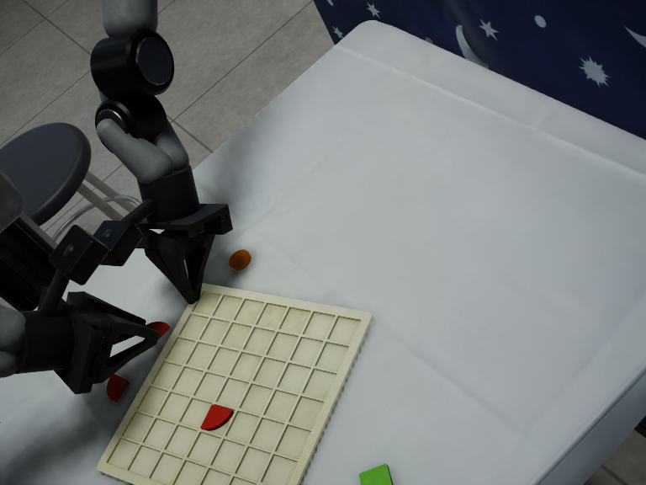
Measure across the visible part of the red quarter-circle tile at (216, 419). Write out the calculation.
True size ≈ 2.4 cm
Opposite edges: (211, 431), (223, 407)
Size in pixels = sqrt((223 - 211)^2 + (431 - 407)^2) = 27 px
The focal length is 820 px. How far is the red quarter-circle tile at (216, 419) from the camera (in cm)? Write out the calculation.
Depth = focal length * true size / size in pixels = 820 * 2.4 / 27 = 72.9 cm
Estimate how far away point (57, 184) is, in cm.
168.6
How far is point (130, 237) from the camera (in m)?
0.777
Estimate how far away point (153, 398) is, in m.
0.833
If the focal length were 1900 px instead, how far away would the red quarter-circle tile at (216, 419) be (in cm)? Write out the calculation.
Depth = focal length * true size / size in pixels = 1900 * 2.4 / 27 = 168.9 cm
